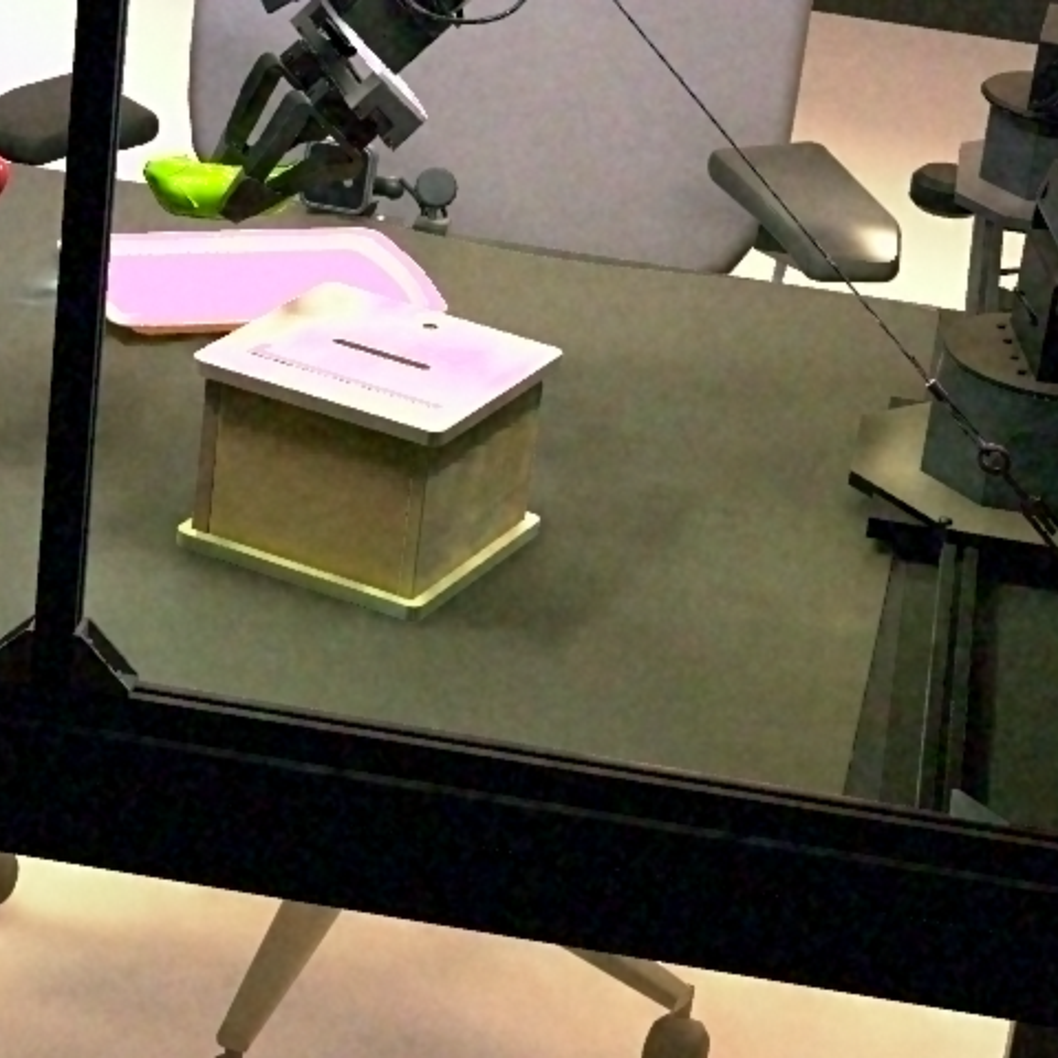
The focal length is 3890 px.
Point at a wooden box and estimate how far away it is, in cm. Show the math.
Position in the image: (378, 479)
Edge pixels: (202, 400), (528, 498)
Apparent span = √((528 − 202)² + (498 − 400)²) = 340 px
Physical span ≈ 19.4 cm
Depth = focal length × physical span / apparent span = 3890 × 19.4 / 340 = 222.0 cm
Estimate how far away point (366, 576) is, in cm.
204.8
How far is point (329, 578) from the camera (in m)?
2.053
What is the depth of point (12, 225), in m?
2.485
